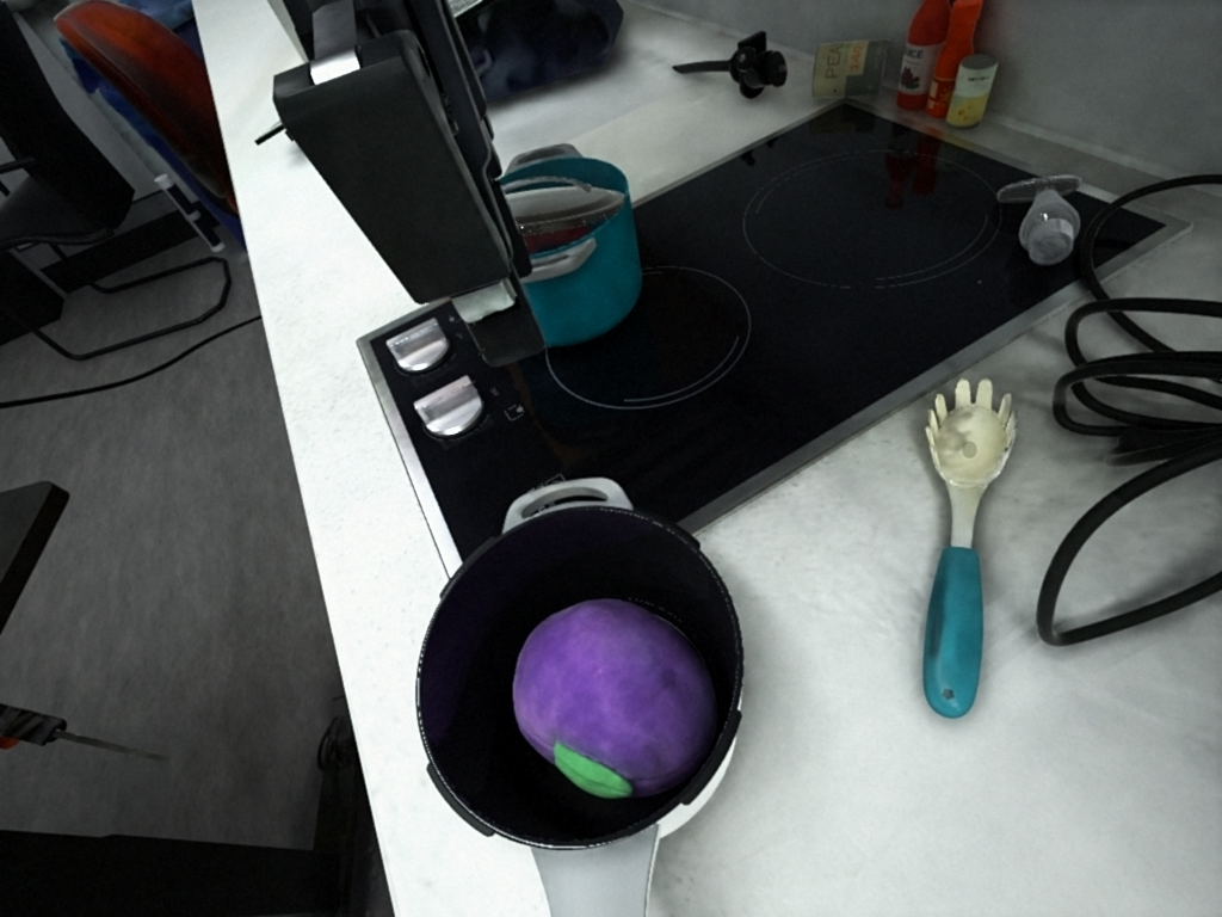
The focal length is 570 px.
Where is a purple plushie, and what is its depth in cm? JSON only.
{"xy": [629, 738], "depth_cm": 19.4}
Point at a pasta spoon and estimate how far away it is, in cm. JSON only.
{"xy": [951, 613], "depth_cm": 24.0}
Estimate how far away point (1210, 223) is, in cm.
35.7
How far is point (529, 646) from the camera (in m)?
0.23
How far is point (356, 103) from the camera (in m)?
0.11
